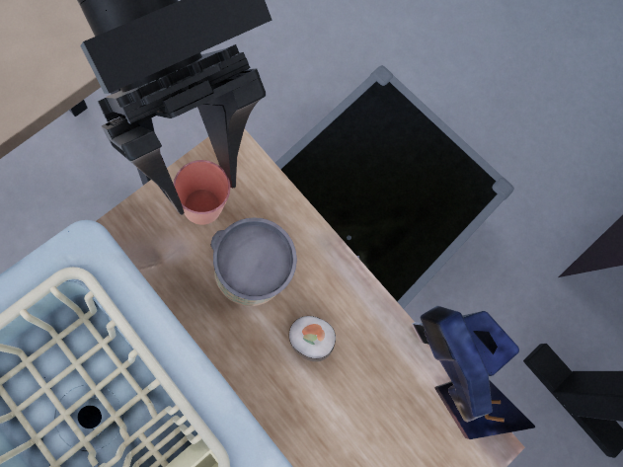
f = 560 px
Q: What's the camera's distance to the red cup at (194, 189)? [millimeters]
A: About 473mm
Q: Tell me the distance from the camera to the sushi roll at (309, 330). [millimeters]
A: About 453mm
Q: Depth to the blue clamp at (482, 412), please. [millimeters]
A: About 448mm
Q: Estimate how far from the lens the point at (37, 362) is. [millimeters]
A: About 412mm
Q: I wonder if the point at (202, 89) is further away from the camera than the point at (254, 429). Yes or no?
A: No
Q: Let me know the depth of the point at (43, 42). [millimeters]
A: About 536mm
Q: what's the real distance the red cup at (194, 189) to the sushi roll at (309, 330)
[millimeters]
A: About 154mm
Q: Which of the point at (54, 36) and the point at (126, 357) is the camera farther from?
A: The point at (54, 36)
